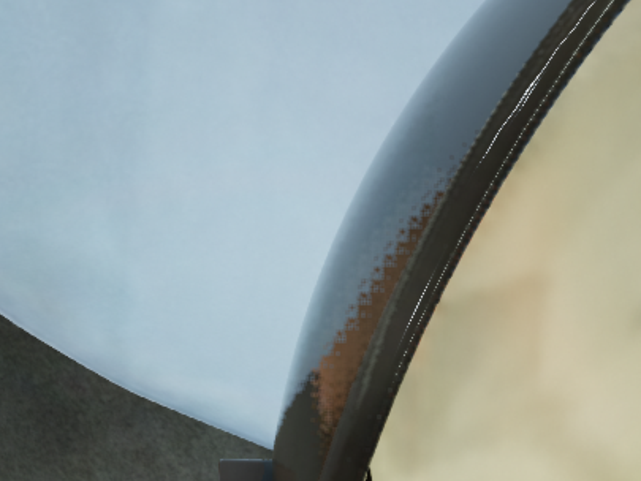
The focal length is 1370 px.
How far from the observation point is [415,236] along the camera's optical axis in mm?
125

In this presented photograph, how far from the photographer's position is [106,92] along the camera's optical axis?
0.363m

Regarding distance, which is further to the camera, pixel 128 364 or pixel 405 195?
pixel 128 364

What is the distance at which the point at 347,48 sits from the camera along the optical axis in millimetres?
350

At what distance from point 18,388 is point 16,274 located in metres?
0.946

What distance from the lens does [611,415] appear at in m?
0.230

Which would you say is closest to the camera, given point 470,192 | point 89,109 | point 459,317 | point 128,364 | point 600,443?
point 470,192

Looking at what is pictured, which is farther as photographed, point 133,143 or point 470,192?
point 133,143

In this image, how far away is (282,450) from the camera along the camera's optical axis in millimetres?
148

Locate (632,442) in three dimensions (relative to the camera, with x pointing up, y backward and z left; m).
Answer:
(-0.034, -0.236, -0.053)

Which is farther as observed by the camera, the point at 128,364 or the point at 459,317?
the point at 128,364

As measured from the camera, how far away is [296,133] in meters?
0.363

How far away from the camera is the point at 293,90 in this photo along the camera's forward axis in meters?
0.359

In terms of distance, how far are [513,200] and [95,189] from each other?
0.200 meters

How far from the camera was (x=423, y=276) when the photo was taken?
122mm

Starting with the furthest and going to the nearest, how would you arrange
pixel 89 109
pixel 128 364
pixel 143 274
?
1. pixel 128 364
2. pixel 143 274
3. pixel 89 109

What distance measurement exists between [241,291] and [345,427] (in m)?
0.264

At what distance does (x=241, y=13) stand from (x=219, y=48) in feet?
0.036

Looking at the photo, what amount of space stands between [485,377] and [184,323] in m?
0.202

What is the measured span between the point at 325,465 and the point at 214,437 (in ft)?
3.659

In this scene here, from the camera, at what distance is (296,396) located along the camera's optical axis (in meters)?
0.147

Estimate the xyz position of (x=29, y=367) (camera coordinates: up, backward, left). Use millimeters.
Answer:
(-121, -1288, 277)

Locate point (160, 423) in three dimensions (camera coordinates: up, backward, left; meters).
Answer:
(-0.167, -1.247, 0.146)
